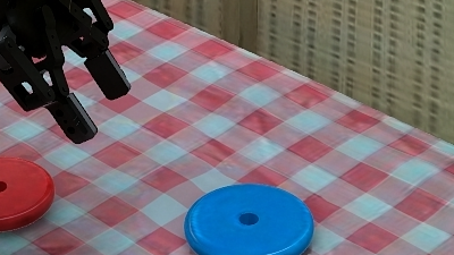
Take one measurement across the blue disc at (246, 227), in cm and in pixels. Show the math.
Real size ≈ 10.8 cm
Endpoints: (183, 227), (314, 227)
Size in the image = 314 − 183 = 131 px
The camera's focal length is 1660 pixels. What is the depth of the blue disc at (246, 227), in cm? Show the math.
Distance = focal length × real size / size in the image = 1660 × 10.8 / 131 = 136.9 cm
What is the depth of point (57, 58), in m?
1.216
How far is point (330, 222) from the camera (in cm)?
140.0
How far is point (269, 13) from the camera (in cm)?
204.1
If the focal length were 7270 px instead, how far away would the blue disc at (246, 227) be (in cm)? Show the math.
Distance = focal length × real size / size in the image = 7270 × 10.8 / 131 = 599.4 cm
